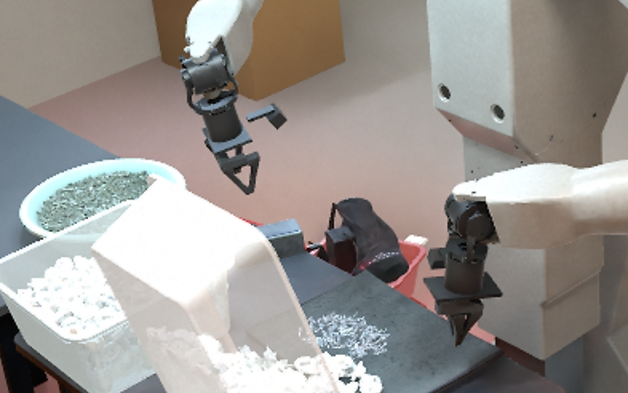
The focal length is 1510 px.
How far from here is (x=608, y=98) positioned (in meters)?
2.468

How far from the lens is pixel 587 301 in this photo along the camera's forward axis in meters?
2.632

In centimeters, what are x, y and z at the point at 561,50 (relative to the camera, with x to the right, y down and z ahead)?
(38.8, -23.0, 235.0)

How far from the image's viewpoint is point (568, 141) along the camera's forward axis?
2.434 meters

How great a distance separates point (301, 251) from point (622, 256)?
1.964 feet

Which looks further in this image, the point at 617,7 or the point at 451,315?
the point at 617,7

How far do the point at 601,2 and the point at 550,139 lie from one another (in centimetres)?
23.3

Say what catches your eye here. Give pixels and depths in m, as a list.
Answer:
- grey mat (432, 361): 2.312 m
- tipped clear bin (232, 363): 2.002 m

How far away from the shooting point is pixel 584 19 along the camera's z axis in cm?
236.2

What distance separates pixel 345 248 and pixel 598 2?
2.800 ft

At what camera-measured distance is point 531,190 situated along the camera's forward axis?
6.819 ft

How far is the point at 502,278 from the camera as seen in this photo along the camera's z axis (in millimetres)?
2601

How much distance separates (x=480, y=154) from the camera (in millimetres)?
2517

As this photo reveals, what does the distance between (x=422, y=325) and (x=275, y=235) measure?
0.353m

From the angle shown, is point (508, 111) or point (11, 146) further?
point (11, 146)

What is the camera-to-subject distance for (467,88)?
7.815 feet

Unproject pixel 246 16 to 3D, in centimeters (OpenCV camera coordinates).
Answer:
(-11.4, -30.6, 257.2)

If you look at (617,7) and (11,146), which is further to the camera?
(11,146)
